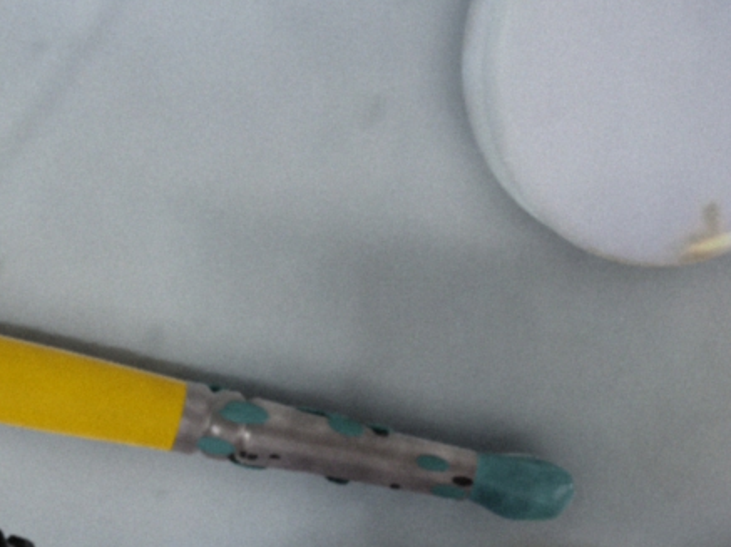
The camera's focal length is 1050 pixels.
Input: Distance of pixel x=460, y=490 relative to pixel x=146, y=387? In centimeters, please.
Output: 5.9 cm
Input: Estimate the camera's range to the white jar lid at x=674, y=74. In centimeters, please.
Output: 16.9 cm
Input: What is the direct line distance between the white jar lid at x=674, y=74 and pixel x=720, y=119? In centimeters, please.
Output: 1.1 cm
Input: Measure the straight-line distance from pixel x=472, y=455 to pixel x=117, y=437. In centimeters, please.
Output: 6.3 cm
